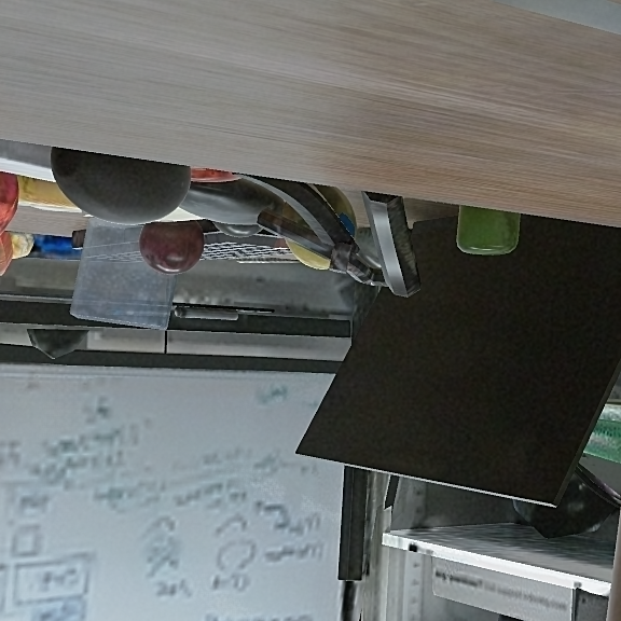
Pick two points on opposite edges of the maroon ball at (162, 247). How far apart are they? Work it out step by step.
Real size ≈ 5.1 cm
Edge pixels: (139, 248), (203, 246)
Size in the image = √((203 − 139)² + (248 − 246)²) = 64 px
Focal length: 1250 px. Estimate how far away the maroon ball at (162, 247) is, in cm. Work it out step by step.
Depth = focal length × real size ÷ size in the image = 1250 × 5.1 ÷ 64 = 99.6 cm
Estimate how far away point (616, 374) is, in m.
0.724
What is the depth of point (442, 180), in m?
0.515
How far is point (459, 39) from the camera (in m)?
0.294
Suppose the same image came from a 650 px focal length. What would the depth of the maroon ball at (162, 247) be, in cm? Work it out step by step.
Depth = focal length × real size ÷ size in the image = 650 × 5.1 ÷ 64 = 51.8 cm
